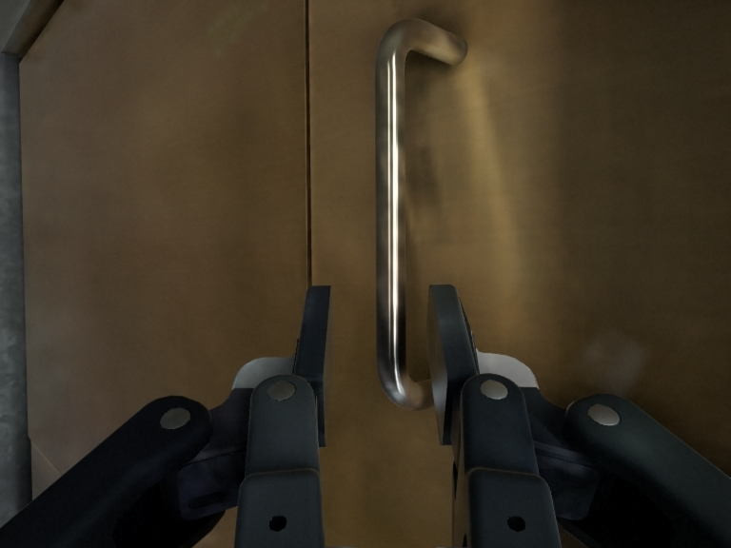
Sideways, where's pixel (508, 264) compared to the fingertips?
(1) left 3.6 centimeters
(2) right 3.6 centimeters
Answer: (2) right 3.6 centimeters
Tell the distance of the fingers tips to pixel (73, 225).
(1) 43.0 centimeters
(2) 77.4 centimeters
Answer: (1) 43.0 centimeters
Is the gripper's aim off pixel (338, 340) by no more than 2 centimeters?
(1) No
(2) Yes
Answer: (1) No
How far forward along the approach axis does pixel (338, 340) sit relative to the gripper's fingertips?
(1) 4.4 centimeters
(2) 3.0 centimeters
Answer: (1) 4.4 centimeters
Looking at the wrist camera feed, what's the up/down separation between pixel (508, 264) and the gripper's pointing line? (Unit: cm)
Answer: up 1.1 centimeters
